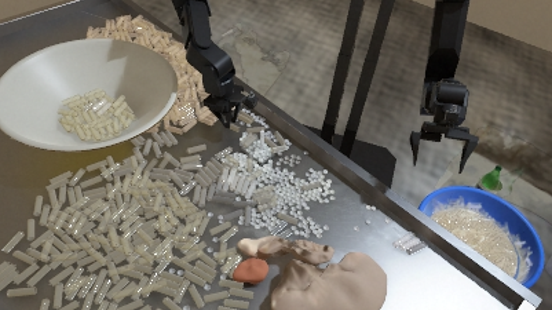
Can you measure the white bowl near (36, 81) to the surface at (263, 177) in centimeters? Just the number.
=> 66.2
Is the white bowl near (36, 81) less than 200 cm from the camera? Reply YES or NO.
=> YES
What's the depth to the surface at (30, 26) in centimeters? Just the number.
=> 146.4
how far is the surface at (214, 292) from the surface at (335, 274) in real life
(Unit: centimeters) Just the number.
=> 25.4
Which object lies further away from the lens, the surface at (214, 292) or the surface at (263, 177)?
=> surface at (263, 177)
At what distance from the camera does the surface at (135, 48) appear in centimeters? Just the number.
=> 122.9
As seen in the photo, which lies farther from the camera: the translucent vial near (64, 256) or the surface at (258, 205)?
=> surface at (258, 205)
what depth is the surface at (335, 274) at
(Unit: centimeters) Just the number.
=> 84.3
